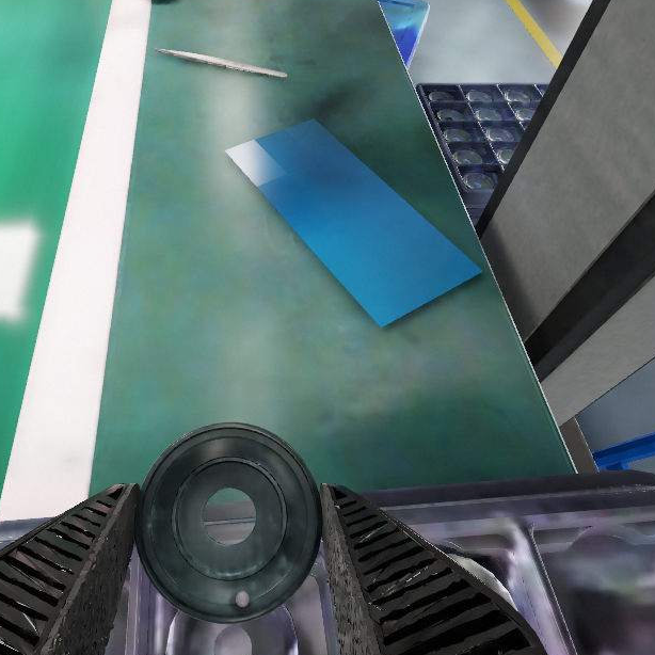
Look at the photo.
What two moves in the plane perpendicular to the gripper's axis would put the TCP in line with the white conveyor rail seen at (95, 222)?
left: 10.5 cm, up: 1.7 cm
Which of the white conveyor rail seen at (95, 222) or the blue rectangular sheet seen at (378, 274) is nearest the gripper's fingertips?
blue rectangular sheet
